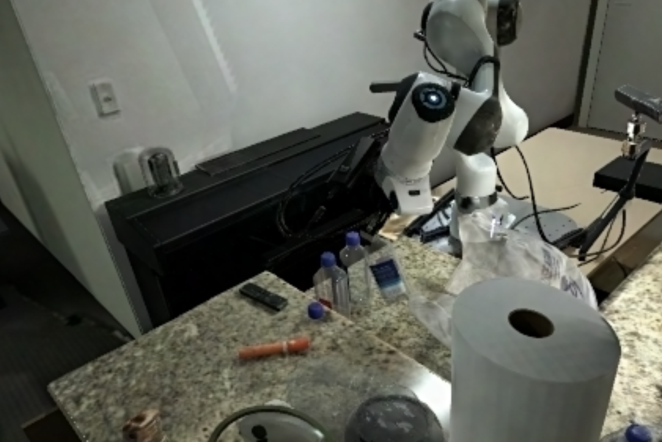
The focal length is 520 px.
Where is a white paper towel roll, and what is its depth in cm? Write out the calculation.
Pixel: (568, 362)
Edges: (451, 397), (600, 435)
Size in the image = √((600 − 451)² + (435 − 397)²) = 154 px
Actual size ≈ 15.3 cm
Depth = focal length × actual size / size in the image = 520 × 15.3 / 154 = 51.7 cm
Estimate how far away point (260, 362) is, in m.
0.935
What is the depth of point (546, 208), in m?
1.758
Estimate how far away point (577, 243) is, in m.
1.563
